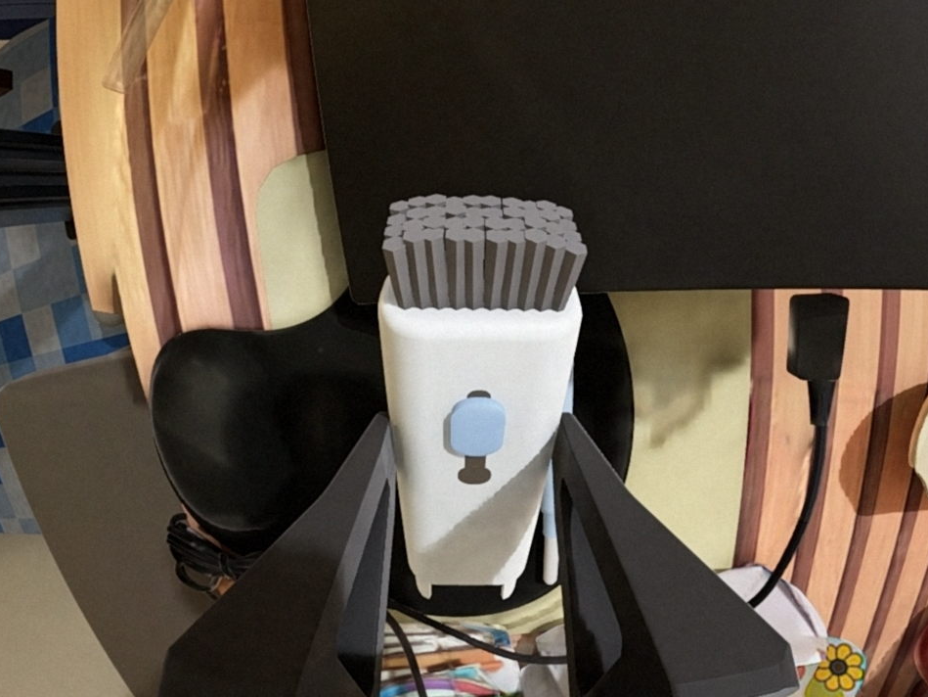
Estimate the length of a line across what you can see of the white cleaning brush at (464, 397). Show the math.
Actual size ≈ 3.6 cm
Endpoints: (386, 392), (563, 404)
Apparent size = √((563 − 386)² + (404 − 392)²) = 177 px
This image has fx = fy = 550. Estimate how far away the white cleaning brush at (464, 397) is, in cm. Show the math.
Depth = focal length × actual size ÷ apparent size = 550 × 3.6 ÷ 177 = 11.2 cm
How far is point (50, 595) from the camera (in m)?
0.874
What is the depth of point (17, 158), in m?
0.462
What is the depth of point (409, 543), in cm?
15.4
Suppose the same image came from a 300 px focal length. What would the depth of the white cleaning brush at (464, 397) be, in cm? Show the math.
Depth = focal length × actual size ÷ apparent size = 300 × 3.6 ÷ 177 = 6.1 cm
